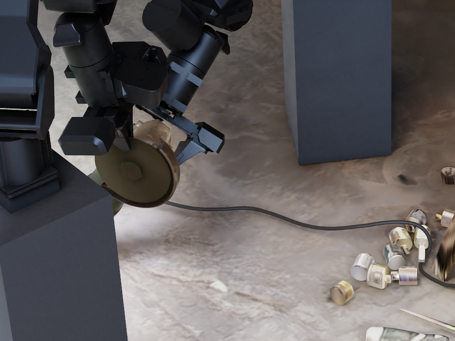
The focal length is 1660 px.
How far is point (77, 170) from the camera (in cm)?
179.3
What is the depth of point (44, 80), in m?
1.69
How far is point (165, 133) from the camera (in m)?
2.15
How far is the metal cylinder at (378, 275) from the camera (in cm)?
229.8
